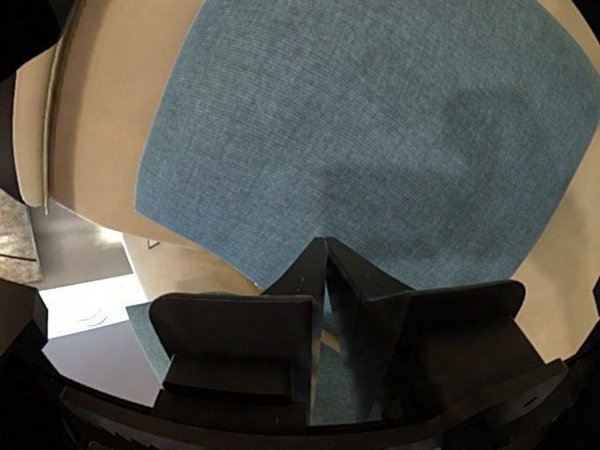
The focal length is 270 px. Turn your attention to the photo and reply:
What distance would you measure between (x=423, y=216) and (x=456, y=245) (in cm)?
3.9

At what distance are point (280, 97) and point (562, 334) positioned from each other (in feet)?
1.368

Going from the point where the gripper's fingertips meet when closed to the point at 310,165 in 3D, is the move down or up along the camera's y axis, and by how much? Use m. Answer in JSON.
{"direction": "up", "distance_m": 0.044}

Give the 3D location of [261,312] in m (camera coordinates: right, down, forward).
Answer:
(-0.006, 0.013, 0.038)

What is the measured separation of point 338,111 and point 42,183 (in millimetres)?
435

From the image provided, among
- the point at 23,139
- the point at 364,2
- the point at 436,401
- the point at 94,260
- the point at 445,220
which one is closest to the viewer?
the point at 436,401

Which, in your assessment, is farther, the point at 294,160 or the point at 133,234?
the point at 133,234

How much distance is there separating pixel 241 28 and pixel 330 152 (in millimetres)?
93

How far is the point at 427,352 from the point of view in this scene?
0.121 feet

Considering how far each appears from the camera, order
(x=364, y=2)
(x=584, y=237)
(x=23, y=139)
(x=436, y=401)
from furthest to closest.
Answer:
(x=23, y=139) > (x=584, y=237) > (x=364, y=2) > (x=436, y=401)

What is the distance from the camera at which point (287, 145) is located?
14.6 centimetres

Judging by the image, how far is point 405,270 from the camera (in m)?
0.178

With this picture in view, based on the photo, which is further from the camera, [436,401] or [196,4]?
[196,4]

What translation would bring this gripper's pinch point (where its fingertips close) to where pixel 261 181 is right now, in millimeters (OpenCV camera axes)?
(-34, -37, 47)

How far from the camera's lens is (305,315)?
38 millimetres

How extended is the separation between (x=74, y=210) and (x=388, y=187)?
440 millimetres

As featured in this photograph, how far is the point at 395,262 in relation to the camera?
176 millimetres

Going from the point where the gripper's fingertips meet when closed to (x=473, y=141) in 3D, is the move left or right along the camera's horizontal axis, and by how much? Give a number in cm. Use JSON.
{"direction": "right", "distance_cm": 9.8}

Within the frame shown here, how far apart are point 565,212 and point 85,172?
24.36 inches

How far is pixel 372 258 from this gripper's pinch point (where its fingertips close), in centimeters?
7.6

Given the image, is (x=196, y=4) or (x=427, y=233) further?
(x=196, y=4)

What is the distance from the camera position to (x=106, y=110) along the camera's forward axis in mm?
238

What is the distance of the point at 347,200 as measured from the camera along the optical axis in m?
0.158

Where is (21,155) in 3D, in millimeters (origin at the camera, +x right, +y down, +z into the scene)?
(-393, -98, 215)

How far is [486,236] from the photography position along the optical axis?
0.537ft

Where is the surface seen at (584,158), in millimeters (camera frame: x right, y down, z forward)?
(333, -77, 174)

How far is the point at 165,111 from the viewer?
0.162 meters
